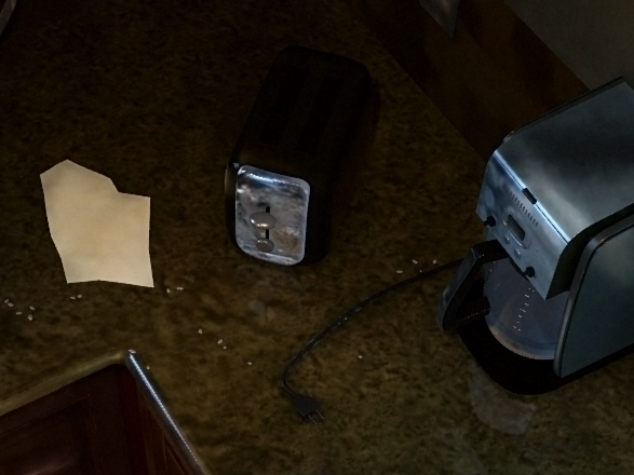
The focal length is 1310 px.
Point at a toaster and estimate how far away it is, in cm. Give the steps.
Position in the image: (328, 96)
Endpoints: (259, 258), (336, 53)
Apparent size = sqrt((336 - 259)^2 + (258 - 53)^2) = 219 px
Real size ≈ 31.2 cm
Distance from the camera = focal length * real size / apparent size = 1310 * 31.2 / 219 = 186.6 cm
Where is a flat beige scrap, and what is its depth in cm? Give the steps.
Position in the image: (100, 228)
Endpoints: (48, 225), (149, 221)
Apparent size = sqrt((149 - 48)^2 + (225 - 221)^2) = 101 px
Real size ≈ 14.3 cm
Distance from the camera = focal length * real size / apparent size = 1310 * 14.3 / 101 = 185.5 cm
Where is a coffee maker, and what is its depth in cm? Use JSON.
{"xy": [620, 186], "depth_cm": 150.7}
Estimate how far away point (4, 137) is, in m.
1.979
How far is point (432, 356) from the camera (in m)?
1.789
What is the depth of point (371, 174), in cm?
197.0
